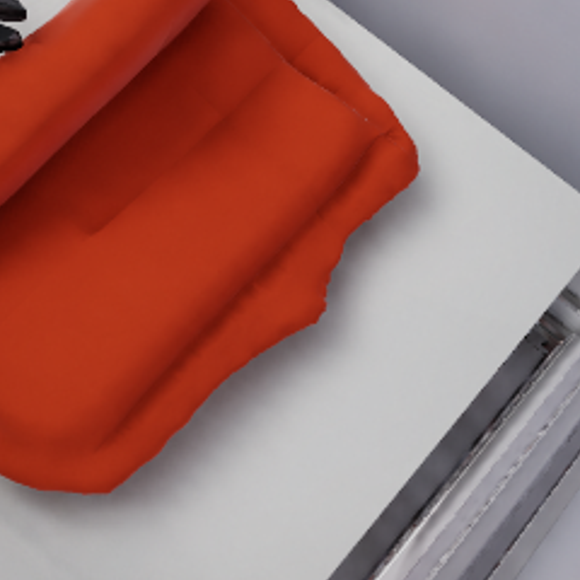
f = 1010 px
Depth to point 146,143, please. (Unit: centimeters) Tell me briefly. -> I'd say 47.8cm.
please estimate depth for point 511,312
(Unit: centimeters) Tell me briefly. -> It's roughly 53.3cm from the lens.
What distance separates point 327,64 from the camera? (Unit: centimeters) Tell me briefly. -> About 53.0cm from the camera.
